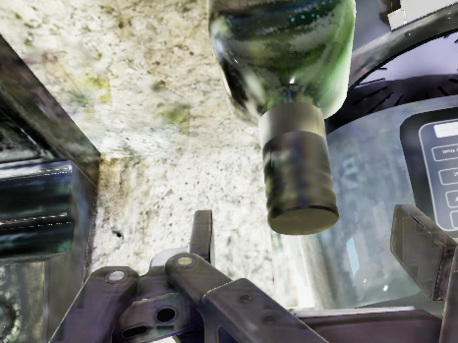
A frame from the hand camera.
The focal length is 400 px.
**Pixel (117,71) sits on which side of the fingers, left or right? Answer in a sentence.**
Aligning the TCP with pixel (117,71) requires a shift to the left.

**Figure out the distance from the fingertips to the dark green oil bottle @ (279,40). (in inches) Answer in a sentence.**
From the end effector fingertips to the dark green oil bottle @ (279,40) it is 3.2 inches.

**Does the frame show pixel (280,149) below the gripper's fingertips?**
No.

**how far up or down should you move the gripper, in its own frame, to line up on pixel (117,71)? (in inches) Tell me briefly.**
Move 1.2 inches up.

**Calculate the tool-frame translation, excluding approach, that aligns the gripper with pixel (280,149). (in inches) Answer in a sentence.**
The alignment correction needed for pixel (280,149) in the gripper's frame is 0.3 inches to the left and 1.0 inches up.

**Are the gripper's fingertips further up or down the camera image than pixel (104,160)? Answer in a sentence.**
In the camera image, the gripper's fingertips appear further down.

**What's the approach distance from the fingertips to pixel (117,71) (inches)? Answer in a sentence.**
Measured along the approach axis, the fingertips are short of pixel (117,71) by 14.7 inches.

